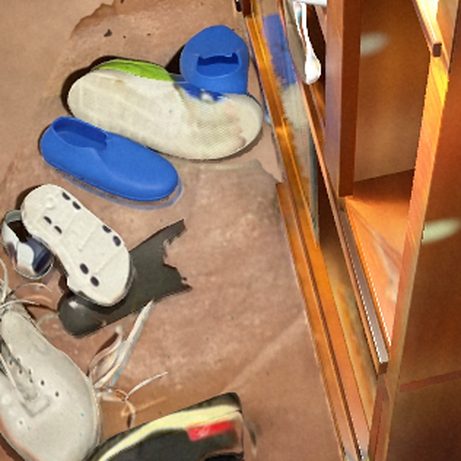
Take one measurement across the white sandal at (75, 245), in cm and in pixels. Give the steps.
Actual size ≈ 7.4 cm
Opposite edges: (57, 259), (105, 224)
Size in pixels = √((105 - 57)² + (259 - 224)²) = 59 px
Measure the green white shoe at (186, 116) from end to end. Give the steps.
Actual size ≈ 25.6 cm
Opposite edges: (75, 83), (254, 137)
Size in pixels = √((254 - 75)² + (137 - 83)²) = 187 px
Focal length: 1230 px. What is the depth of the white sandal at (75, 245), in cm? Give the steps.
Depth = focal length × actual size / size in pixels = 1230 × 7.4 / 59 = 154.3 cm
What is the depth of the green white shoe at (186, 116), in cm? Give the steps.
Depth = focal length × actual size / size in pixels = 1230 × 25.6 / 187 = 168.4 cm
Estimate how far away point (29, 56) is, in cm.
176.7
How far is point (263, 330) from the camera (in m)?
1.54
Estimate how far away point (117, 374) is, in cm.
151.3
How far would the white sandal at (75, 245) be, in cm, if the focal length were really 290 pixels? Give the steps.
Depth = focal length × actual size / size in pixels = 290 × 7.4 / 59 = 36.4 cm
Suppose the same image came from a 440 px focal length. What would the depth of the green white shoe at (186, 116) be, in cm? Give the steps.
Depth = focal length × actual size / size in pixels = 440 × 25.6 / 187 = 60.2 cm
